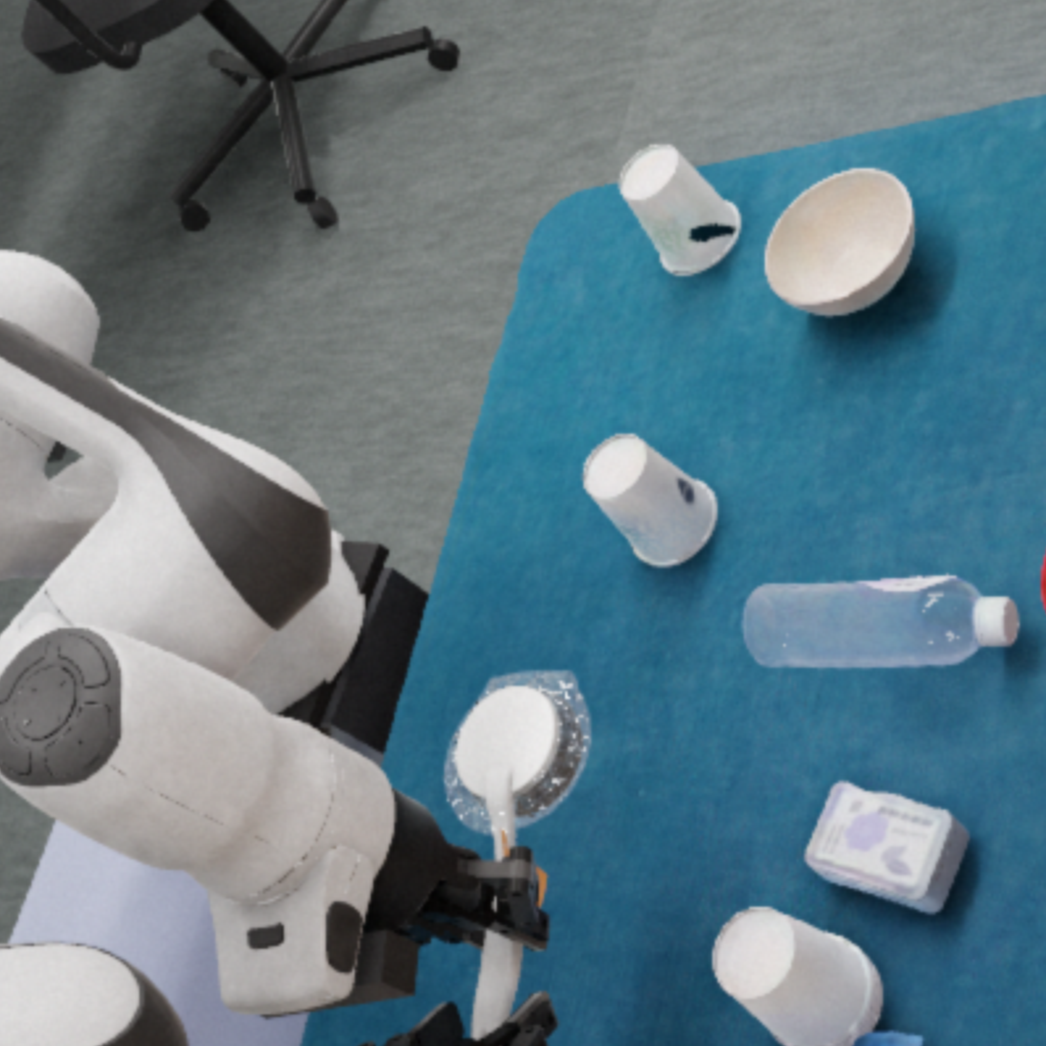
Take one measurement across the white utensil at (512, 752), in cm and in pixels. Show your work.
Real span ≈ 10.4 cm
Opposite edges: (454, 812), (577, 688)
Apparent span = √((577 - 454)² + (812 - 688)²) = 175 px
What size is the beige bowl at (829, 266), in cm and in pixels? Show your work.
Real span ≈ 12.0 cm
Opposite edges: (786, 300), (902, 184)
Apparent span = √((902 - 786)² + (300 - 184)²) = 164 px
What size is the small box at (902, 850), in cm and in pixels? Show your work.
Real span ≈ 9.2 cm
Opposite edges: (817, 823), (959, 869)
Apparent span = √((959 - 817)² + (869 - 823)²) = 149 px
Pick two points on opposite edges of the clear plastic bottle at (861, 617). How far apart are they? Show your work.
Real span ≈ 5.5 cm
Opposite edges: (860, 581), (864, 667)
Apparent span = √((864 - 860)² + (667 - 581)²) = 86 px
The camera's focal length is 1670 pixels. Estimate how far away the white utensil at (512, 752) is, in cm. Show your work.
Distance from the camera = focal length × real span / apparent span = 1670 × 10.4 / 175 = 99.2 cm
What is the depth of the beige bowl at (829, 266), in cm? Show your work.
Distance from the camera = focal length × real span / apparent span = 1670 × 12.0 / 164 = 122.2 cm
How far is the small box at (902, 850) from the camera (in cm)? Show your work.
Distance from the camera = focal length × real span / apparent span = 1670 × 9.2 / 149 = 103.1 cm
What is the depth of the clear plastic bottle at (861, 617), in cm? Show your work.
Distance from the camera = focal length × real span / apparent span = 1670 × 5.5 / 86 = 106.8 cm
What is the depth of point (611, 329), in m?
1.376
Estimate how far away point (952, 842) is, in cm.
99.5
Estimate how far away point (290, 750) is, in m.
0.757
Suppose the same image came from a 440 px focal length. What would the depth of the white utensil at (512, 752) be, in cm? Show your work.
Distance from the camera = focal length × real span / apparent span = 440 × 10.4 / 175 = 26.1 cm
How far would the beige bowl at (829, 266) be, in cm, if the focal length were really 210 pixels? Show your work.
Distance from the camera = focal length × real span / apparent span = 210 × 12.0 / 164 = 15.4 cm
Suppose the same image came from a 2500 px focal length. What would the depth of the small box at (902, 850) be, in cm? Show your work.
Distance from the camera = focal length × real span / apparent span = 2500 × 9.2 / 149 = 154.4 cm
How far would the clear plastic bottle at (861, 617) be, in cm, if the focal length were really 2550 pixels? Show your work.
Distance from the camera = focal length × real span / apparent span = 2550 × 5.5 / 86 = 163.1 cm
